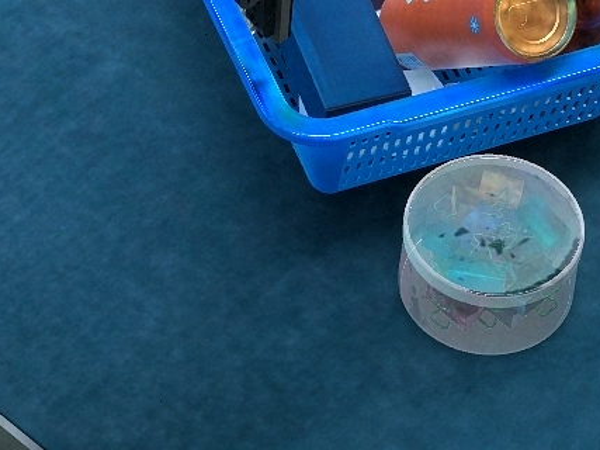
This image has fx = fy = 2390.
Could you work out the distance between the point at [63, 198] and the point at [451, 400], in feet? around 1 foot
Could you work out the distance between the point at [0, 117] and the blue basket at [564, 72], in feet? around 1 foot
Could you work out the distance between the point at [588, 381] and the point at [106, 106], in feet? around 1 foot
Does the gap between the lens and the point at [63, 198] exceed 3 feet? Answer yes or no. yes
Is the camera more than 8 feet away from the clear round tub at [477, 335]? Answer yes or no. no
